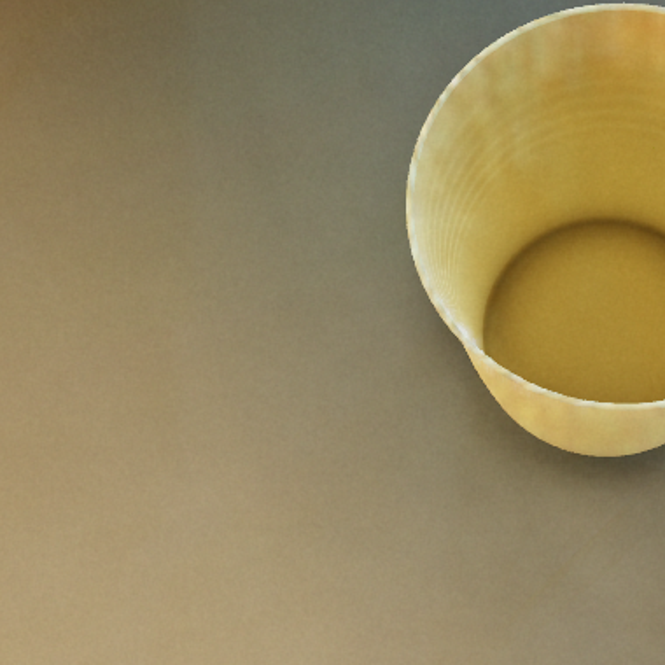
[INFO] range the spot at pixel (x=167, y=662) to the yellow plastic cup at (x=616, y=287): 4.9 inches
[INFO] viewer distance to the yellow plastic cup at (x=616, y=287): 20.7 inches
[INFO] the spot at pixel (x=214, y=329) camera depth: 20.9 inches
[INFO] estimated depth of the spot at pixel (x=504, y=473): 20.4 inches
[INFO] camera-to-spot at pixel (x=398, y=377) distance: 20.7 inches
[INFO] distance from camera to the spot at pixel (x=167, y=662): 20.1 inches
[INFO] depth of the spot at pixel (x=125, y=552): 20.4 inches
